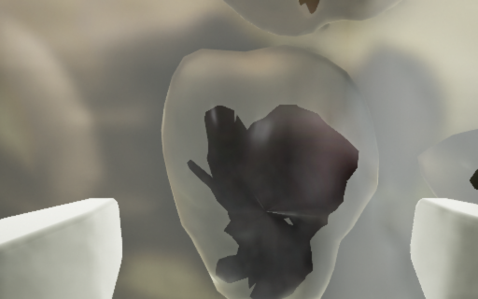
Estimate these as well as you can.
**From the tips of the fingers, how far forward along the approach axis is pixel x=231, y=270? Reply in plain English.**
Roughly 0.7 cm.

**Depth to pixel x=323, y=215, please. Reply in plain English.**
It's 9.0 cm away.

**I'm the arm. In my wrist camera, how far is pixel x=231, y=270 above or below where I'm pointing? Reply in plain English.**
A correction of 1.4 cm down.

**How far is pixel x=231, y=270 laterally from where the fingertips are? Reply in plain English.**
For pixel x=231, y=270: 0.6 cm left.

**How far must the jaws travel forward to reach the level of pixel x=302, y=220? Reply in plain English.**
Close to 0.5 cm.

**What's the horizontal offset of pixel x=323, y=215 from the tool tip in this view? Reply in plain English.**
My estimate is 1.0 cm right.

